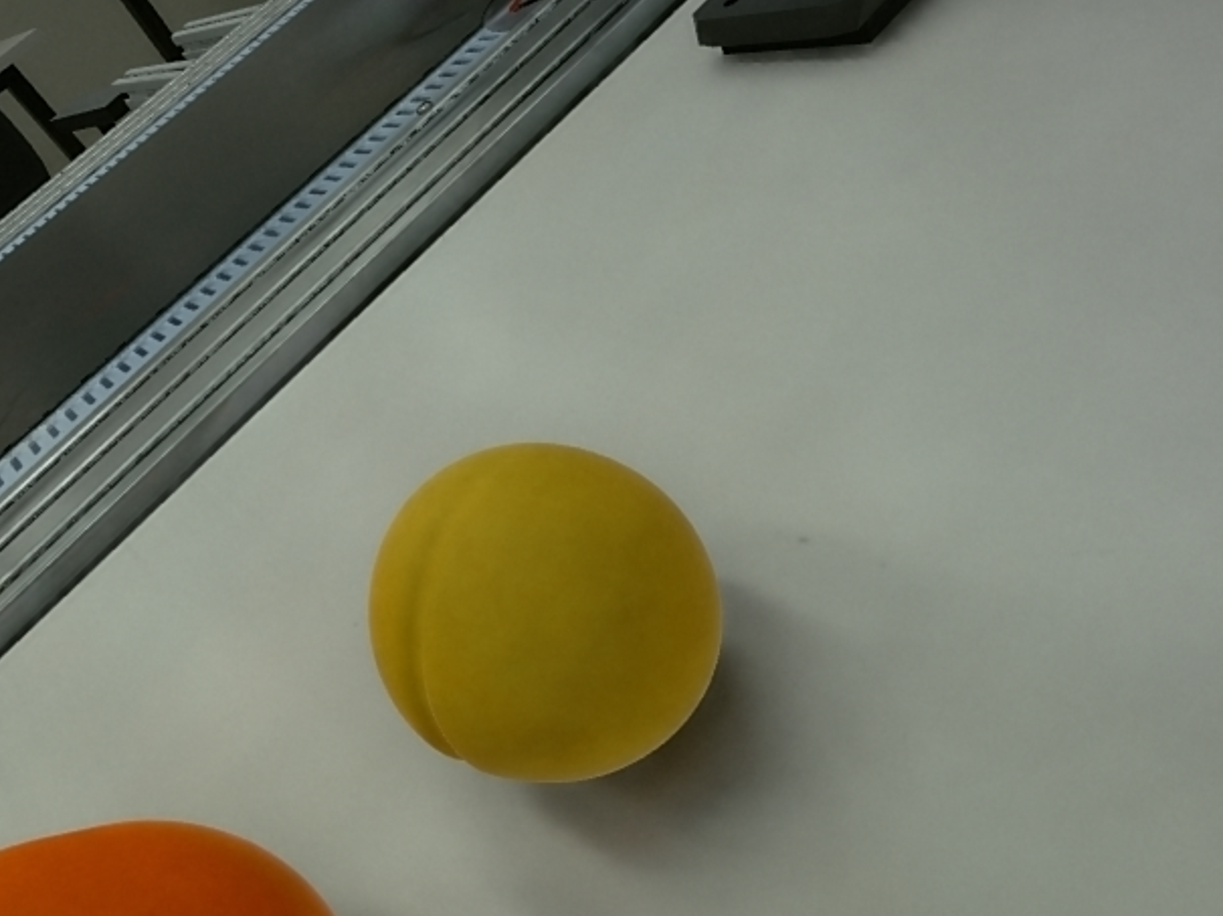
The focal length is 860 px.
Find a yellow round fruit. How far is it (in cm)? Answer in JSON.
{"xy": [508, 650], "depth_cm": 12.1}
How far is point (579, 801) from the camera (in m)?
0.16
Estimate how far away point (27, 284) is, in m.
0.58
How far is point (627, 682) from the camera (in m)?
0.12
